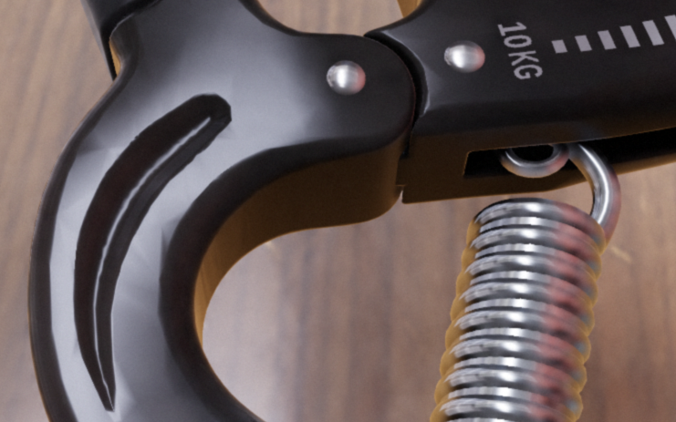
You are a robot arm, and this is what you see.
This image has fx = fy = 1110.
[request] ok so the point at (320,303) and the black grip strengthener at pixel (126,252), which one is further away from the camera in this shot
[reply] The point at (320,303).
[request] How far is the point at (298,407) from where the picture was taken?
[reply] 22.3 centimetres.
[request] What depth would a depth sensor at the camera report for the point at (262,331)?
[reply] 23.1 centimetres.
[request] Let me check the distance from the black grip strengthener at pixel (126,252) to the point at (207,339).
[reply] 12.4 centimetres.
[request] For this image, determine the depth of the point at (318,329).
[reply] 23.2 centimetres.
